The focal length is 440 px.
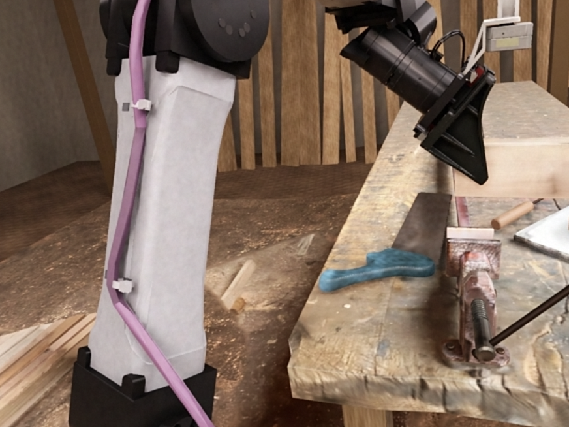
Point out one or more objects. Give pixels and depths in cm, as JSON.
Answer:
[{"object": "blue handled handsaw", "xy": [427, 212], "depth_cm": 83.4}]

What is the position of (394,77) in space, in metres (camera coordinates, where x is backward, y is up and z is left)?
(-0.469, 0.149, -0.121)

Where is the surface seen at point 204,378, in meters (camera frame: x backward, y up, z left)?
(-0.294, -0.106, 0.051)

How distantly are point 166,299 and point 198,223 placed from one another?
49 millimetres

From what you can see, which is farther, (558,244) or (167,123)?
(558,244)

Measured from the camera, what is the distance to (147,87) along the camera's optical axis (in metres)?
0.26

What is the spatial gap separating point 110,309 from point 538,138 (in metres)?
0.45

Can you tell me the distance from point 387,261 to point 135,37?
1.673ft

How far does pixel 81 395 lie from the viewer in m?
0.29

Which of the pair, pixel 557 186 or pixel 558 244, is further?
pixel 558 244

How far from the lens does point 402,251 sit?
681mm

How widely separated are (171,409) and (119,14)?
0.794 feet

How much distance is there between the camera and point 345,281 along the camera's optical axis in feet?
2.09

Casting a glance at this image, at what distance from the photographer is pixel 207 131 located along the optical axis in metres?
0.28

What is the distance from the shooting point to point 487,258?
0.47 m

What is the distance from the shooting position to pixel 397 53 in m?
0.46

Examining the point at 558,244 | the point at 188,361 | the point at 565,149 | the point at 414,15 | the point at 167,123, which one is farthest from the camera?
the point at 558,244

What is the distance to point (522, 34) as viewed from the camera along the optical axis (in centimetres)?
40.0
